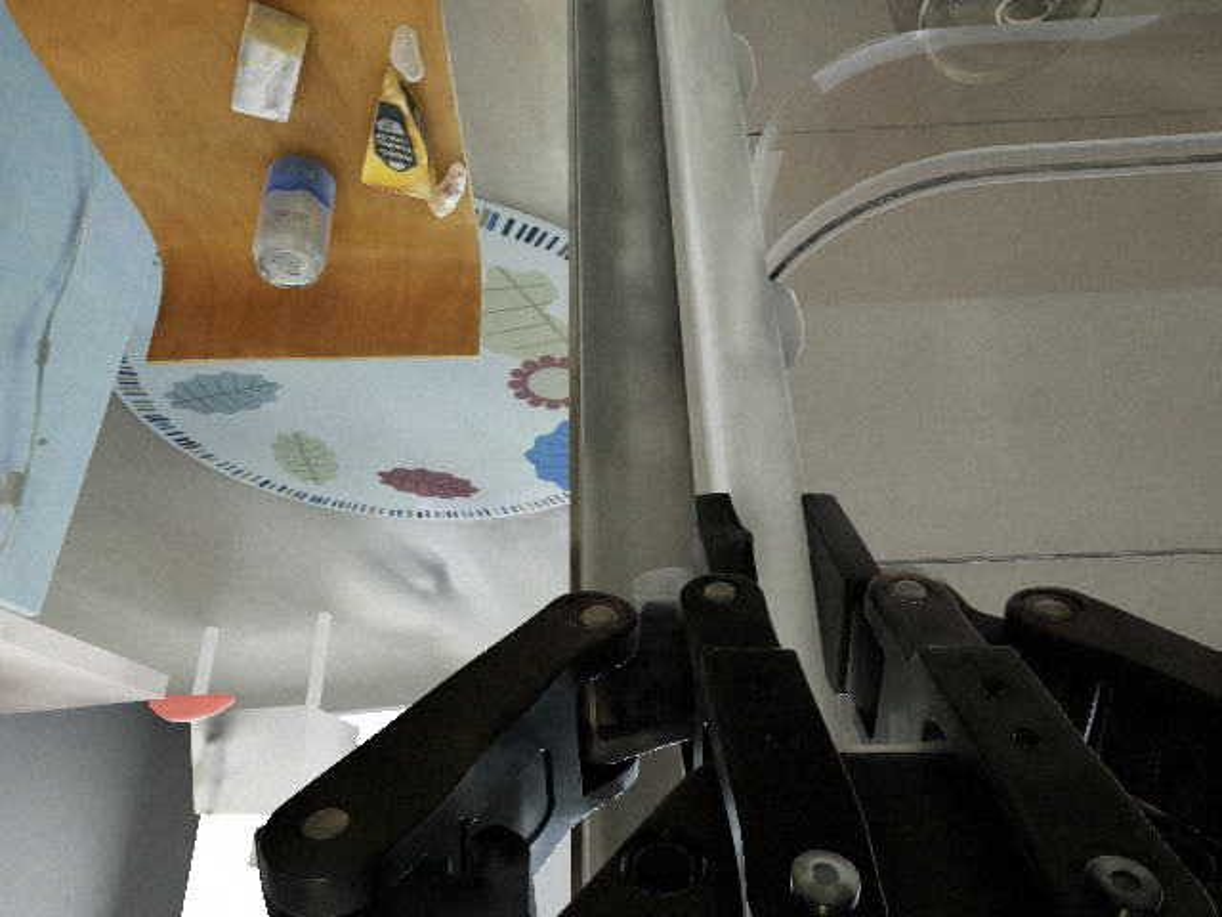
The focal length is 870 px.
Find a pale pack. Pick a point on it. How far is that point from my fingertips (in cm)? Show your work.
Where the fingertips would meet: at (757, 542), depth ≈ 17.4 cm
Pale pack: at (256, 69), depth ≈ 70.9 cm
Ahead = object depth - fingertip depth = 70.9 - 17.4 = 53.5 cm
Right of the fingertips ≈ -31.8 cm
Down from the fingertips ≈ -33.3 cm
Straight-line distance = sqrt(ahead^2 + right^2 + down^2) = sqrt(53.5^2 + (-31.8)^2 + (-33.3)^2) = 70.6 cm
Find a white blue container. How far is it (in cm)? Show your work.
Location: (298, 253)
Edges: (283, 288), (305, 158)
Size in pixels = sqrt((305 - 283)^2 + (288 - 158)^2) = 132 px
Real size ≈ 12.9 cm
Distance from the camera = focal length * real size / size in pixels = 870 * 12.9 / 132 = 85.0 cm
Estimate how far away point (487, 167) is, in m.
1.611
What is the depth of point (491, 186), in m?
1.651
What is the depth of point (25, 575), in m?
1.094
